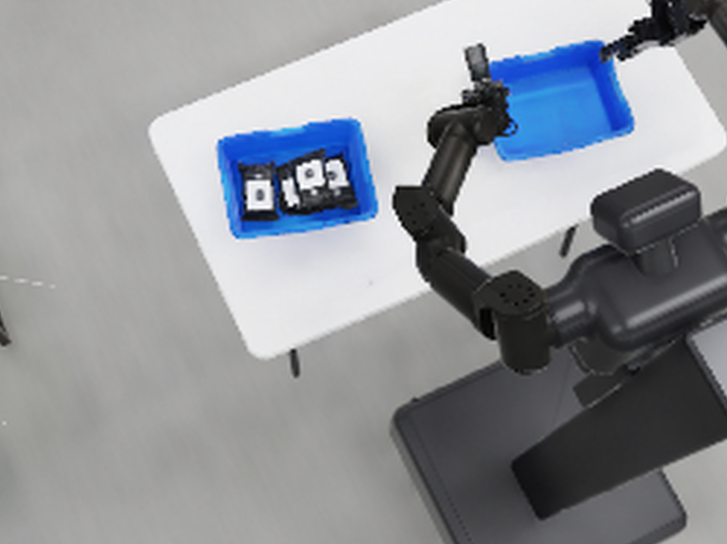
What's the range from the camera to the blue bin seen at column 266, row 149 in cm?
234 cm

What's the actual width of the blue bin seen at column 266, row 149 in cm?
32 cm

